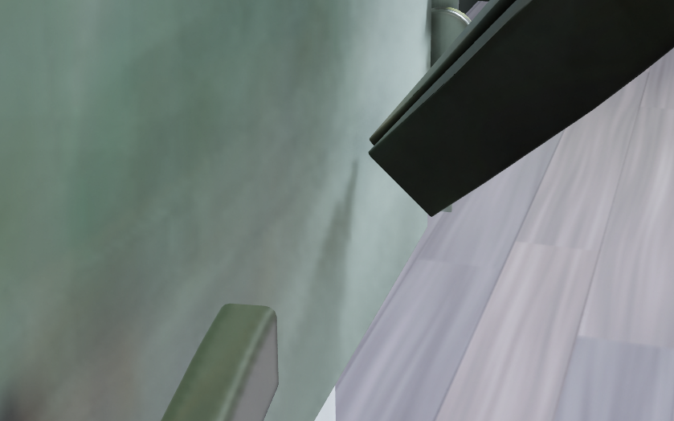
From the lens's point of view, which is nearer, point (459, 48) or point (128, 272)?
point (128, 272)

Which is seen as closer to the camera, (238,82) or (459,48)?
(238,82)

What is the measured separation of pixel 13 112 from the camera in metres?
0.11

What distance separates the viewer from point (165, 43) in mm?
142

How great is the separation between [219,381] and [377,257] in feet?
0.47

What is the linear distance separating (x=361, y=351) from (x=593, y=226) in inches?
24.79

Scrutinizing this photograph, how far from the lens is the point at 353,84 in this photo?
221 millimetres

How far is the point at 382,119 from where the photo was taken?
0.24 metres

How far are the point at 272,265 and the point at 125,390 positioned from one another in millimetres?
50

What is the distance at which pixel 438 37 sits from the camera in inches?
10.98

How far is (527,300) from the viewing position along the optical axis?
6.166 feet

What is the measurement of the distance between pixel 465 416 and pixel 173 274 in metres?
1.45

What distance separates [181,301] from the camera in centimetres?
15.5

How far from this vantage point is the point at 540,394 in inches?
63.55

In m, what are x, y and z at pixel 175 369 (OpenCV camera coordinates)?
(-0.021, 0.021, 0.155)

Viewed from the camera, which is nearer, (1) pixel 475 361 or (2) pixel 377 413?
(2) pixel 377 413

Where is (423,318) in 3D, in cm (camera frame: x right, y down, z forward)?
(13.4, 16.7, 182.5)

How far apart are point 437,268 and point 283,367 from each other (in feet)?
5.92

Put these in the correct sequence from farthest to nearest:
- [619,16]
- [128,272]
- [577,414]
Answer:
[577,414], [619,16], [128,272]

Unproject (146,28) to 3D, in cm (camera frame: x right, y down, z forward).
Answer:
(-2.2, -2.1, 13.7)

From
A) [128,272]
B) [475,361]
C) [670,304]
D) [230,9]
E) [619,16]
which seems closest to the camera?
[128,272]

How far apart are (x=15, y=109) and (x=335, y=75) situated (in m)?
0.10

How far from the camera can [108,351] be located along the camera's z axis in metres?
0.14
